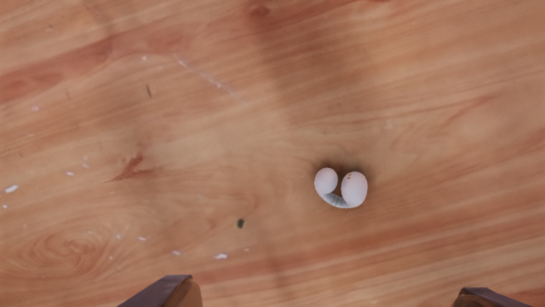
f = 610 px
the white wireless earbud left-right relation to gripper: right
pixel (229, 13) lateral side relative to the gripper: left
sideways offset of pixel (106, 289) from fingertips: 11 cm to the left
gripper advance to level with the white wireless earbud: 16 cm
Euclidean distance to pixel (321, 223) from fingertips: 23 cm
